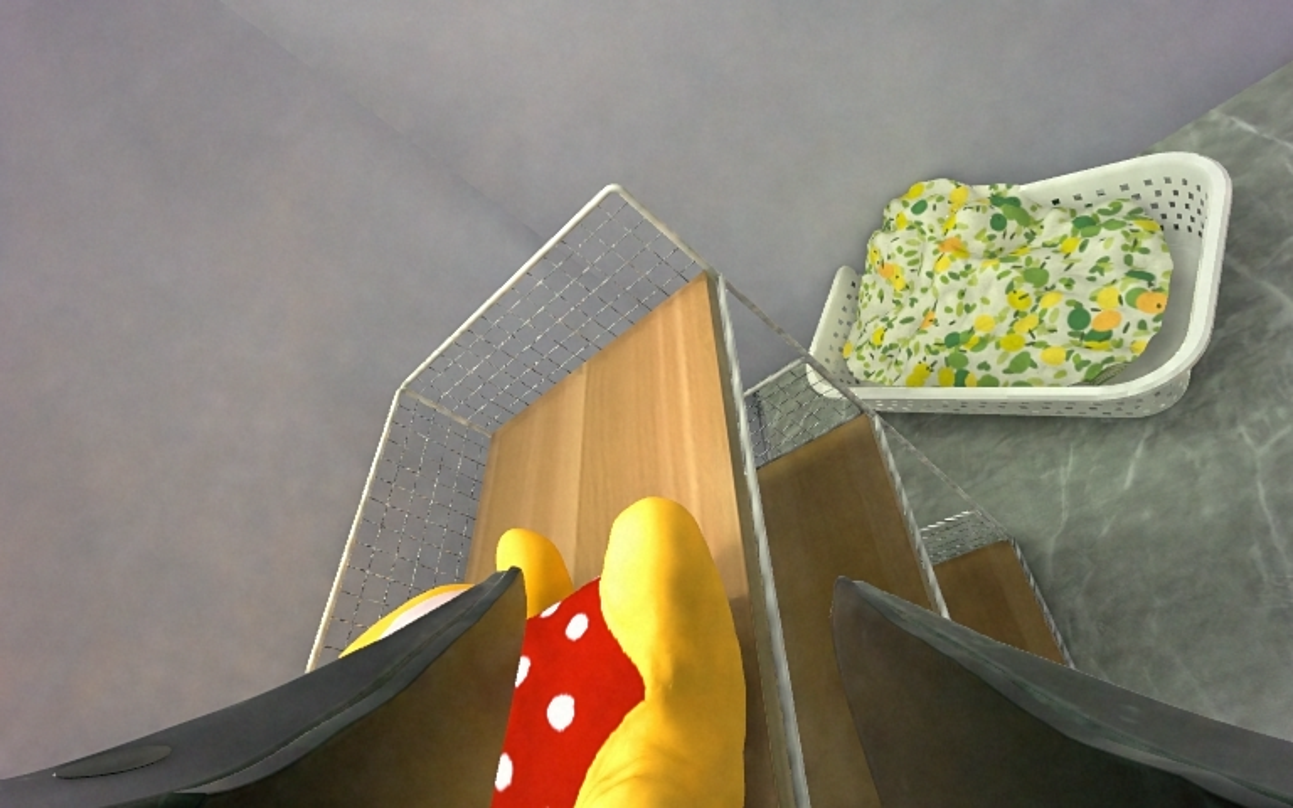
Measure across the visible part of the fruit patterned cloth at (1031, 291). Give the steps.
Physical size ~ 28.1 cm
Endpoints: (862, 277), (1166, 303)
Size in the image = sqrt((1166 - 862)**2 + (303 - 277)**2) = 305 px
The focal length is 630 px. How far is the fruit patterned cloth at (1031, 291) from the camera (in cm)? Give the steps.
Depth = focal length * physical size / size in the image = 630 * 28.1 / 305 = 58.0 cm
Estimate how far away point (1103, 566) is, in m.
0.497
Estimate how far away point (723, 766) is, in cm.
14.8
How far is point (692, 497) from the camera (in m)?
0.250
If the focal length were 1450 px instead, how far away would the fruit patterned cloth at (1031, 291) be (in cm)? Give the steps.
Depth = focal length * physical size / size in the image = 1450 * 28.1 / 305 = 133.6 cm
